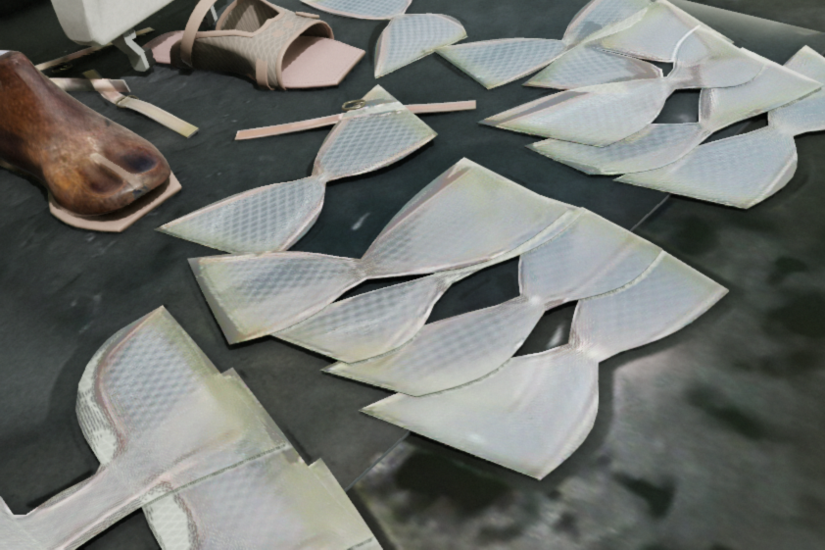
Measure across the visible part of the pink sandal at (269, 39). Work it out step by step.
Actual span ≈ 15.6 cm
Opposite edges: (188, 20), (358, 61)
Span in pixels = √((358 - 188)² + (61 - 20)²) = 175 px
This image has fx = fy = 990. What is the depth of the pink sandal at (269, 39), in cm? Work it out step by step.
Distance from the camera = focal length · actual span / span in pixels = 990 · 15.6 / 175 = 88.3 cm
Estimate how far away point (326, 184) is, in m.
0.74
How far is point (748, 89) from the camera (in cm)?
75.0
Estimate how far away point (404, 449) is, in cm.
52.9
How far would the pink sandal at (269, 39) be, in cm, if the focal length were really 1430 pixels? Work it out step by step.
Distance from the camera = focal length · actual span / span in pixels = 1430 · 15.6 / 175 = 127.5 cm
